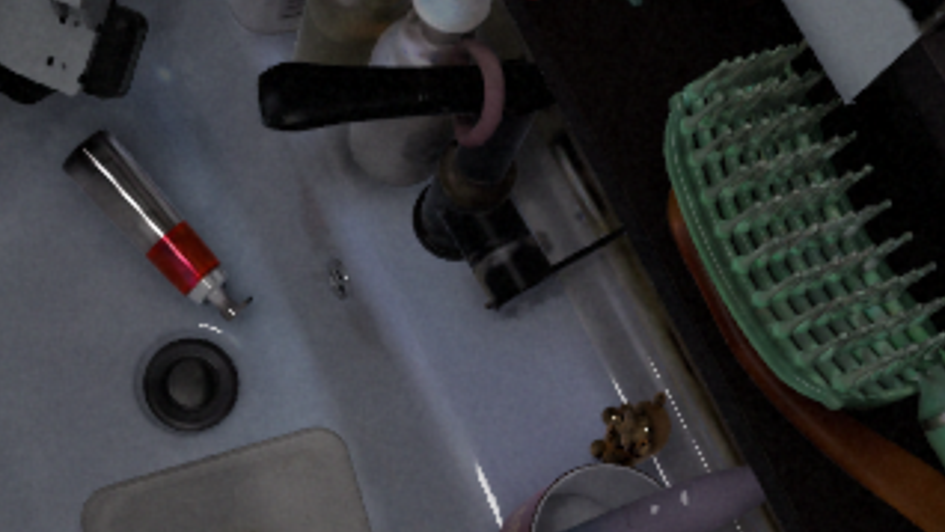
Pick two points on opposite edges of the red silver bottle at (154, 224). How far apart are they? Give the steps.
True size ~ 15.2 cm
Endpoints: (80, 145), (240, 314)
Size in pixels = sqrt((240 - 80)**2 + (314 - 145)**2) = 233 px
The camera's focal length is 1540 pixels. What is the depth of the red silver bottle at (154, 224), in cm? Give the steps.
Distance = focal length * true size / size in pixels = 1540 * 15.2 / 233 = 100.5 cm
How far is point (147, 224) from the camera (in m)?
1.002
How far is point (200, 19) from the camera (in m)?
1.001
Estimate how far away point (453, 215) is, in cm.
84.5
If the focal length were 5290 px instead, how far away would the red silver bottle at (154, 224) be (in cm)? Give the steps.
Distance = focal length * true size / size in pixels = 5290 * 15.2 / 233 = 345.1 cm
